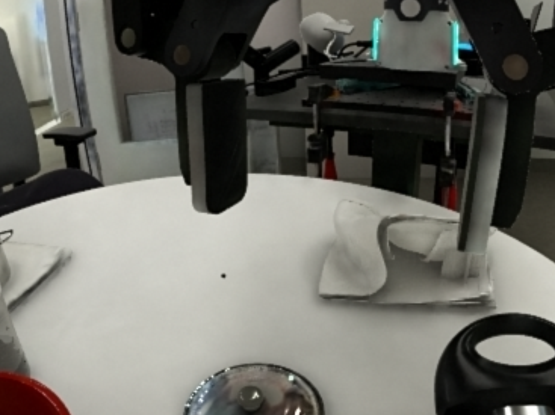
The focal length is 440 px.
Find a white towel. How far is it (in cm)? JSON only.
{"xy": [366, 272], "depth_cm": 40.5}
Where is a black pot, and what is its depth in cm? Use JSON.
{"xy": [468, 399], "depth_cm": 16.7}
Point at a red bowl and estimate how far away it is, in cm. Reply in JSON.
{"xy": [34, 412], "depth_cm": 23.0}
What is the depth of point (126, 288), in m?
0.422
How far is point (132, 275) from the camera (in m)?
0.445
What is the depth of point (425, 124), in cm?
61.9
